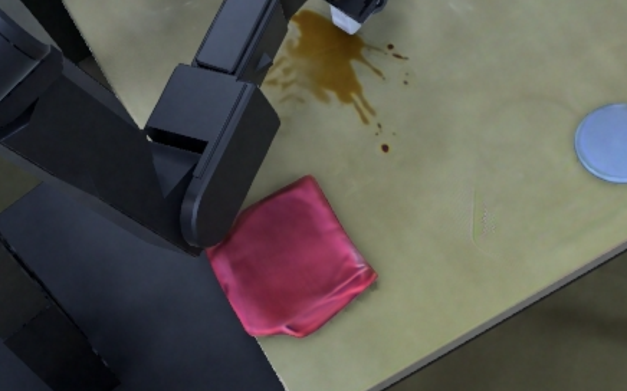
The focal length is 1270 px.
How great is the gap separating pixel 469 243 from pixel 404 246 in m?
0.071

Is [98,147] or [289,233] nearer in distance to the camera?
[98,147]

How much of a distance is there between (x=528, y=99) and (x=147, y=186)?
0.533m

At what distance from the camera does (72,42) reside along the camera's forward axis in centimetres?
242.2

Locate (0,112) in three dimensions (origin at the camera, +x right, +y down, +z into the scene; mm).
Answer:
(-243, -64, 978)

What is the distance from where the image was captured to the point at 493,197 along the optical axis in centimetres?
144.8

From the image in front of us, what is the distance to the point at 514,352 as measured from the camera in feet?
7.040

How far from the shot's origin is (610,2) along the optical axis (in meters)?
1.538

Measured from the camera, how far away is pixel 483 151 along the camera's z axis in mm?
1474

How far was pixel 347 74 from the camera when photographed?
5.046 feet

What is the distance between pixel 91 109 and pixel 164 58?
1.739 feet

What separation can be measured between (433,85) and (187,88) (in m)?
0.369

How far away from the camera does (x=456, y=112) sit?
1.499 metres

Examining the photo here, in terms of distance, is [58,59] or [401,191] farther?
[401,191]

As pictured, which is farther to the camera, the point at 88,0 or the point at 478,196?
the point at 88,0

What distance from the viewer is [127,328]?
1.971m

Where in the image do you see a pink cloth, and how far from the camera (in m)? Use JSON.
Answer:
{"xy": [302, 270], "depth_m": 1.428}

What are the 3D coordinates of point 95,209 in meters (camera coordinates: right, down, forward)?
(-0.203, 0.013, 1.181)
